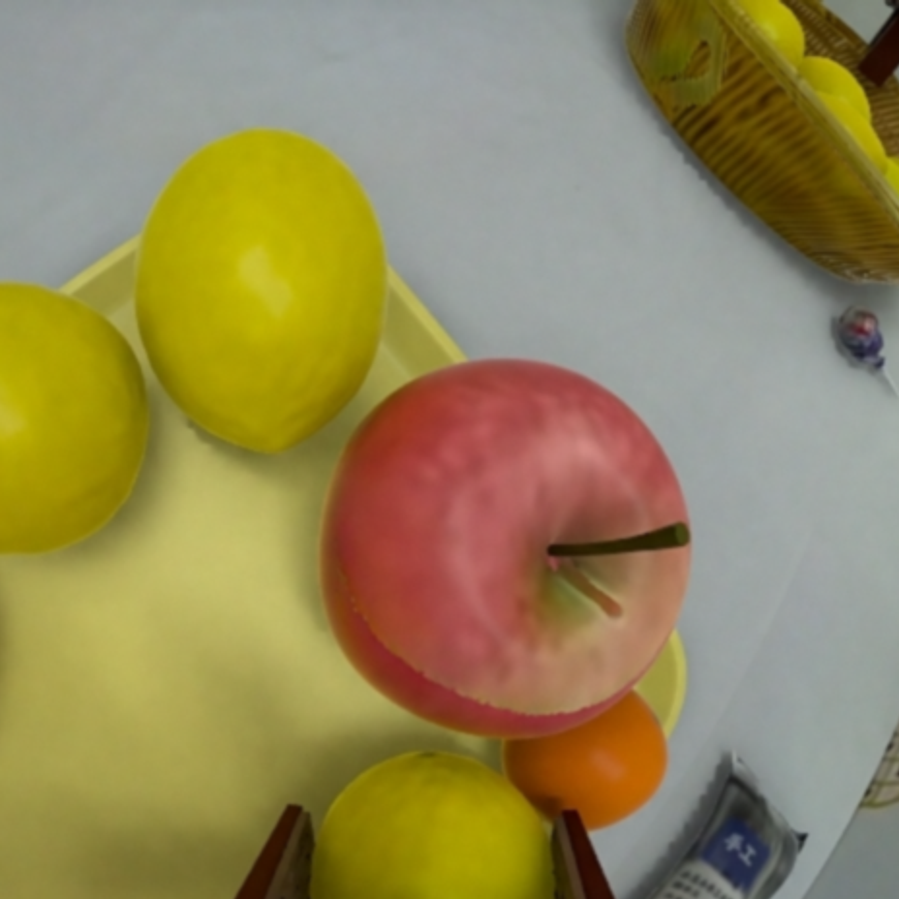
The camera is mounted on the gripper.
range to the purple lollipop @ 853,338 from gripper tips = 295 mm
